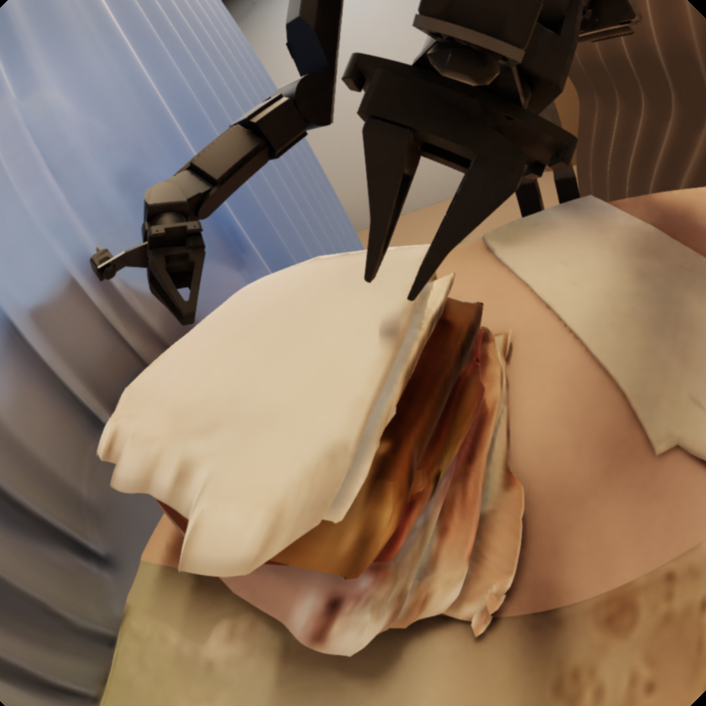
Q: Is it the folded white shirt at <281, 455> or the point at <521, 430> that's closer to the camera?
(1) the folded white shirt at <281, 455> (2) the point at <521, 430>
A: (1) the folded white shirt at <281, 455>
Q: Which is further off, the beige shirt at <609, 268> or the point at <480, 673>?
(1) the beige shirt at <609, 268> (2) the point at <480, 673>
A: (1) the beige shirt at <609, 268>
Q: How far is the beige shirt at <609, 268> from the folded white shirt at <281, 455>?
(1) 39.2 centimetres (2) 10.8 centimetres (3) 20.6 centimetres (4) 74.9 centimetres
A: (1) 39.2 centimetres
Q: Range to the point at <193, 335>?
(1) 29.6 centimetres (2) 58.3 centimetres
A: (1) 29.6 centimetres
Q: Which would the camera see as farther away: the point at <631, 516> or the point at <634, 363>?
(1) the point at <631, 516> (2) the point at <634, 363>
A: (2) the point at <634, 363>
